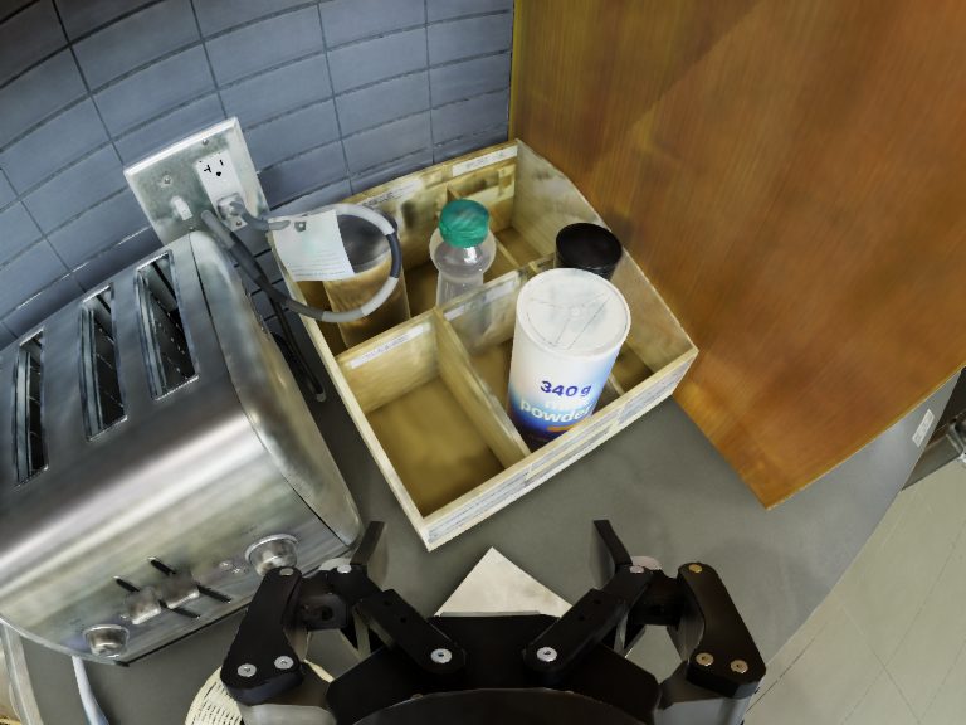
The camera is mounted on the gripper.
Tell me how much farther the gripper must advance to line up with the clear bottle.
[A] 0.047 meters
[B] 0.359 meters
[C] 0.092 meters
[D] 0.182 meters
D
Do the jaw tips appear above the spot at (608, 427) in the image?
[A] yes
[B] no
B
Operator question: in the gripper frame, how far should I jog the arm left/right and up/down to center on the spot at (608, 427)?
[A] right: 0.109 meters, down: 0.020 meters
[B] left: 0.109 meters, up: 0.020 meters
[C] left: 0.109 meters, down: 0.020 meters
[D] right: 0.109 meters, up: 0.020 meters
A
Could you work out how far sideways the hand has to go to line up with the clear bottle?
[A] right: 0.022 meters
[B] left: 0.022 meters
B
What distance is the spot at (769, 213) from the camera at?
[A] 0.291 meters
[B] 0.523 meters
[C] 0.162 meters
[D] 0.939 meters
A
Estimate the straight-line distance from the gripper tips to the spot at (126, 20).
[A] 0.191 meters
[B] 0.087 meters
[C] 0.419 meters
C
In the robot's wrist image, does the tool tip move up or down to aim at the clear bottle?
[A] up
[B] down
A
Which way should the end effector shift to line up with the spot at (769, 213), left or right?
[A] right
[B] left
A
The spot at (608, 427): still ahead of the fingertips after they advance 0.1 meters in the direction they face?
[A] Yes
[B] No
A
